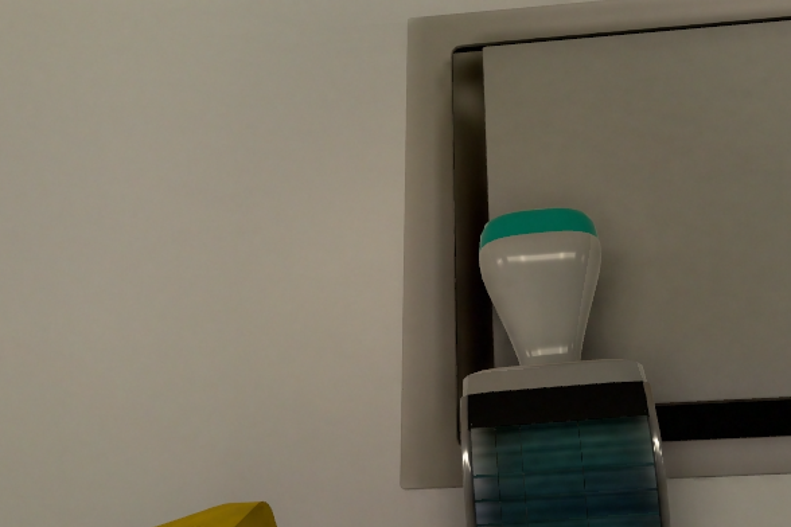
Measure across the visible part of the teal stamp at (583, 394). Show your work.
Physical size ≈ 3.7 cm
Endpoints: (461, 396), (652, 393)
Size in pixels = sqrt((652 - 461)^2 + (396 - 393)^2) = 191 px
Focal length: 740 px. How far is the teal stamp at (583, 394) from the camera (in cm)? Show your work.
Depth = focal length * physical size / size in pixels = 740 * 3.7 / 191 = 14.3 cm
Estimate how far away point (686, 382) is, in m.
0.166
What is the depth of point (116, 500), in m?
0.169
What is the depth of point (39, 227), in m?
0.202
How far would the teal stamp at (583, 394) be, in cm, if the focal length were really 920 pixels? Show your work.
Depth = focal length * physical size / size in pixels = 920 * 3.7 / 191 = 17.8 cm
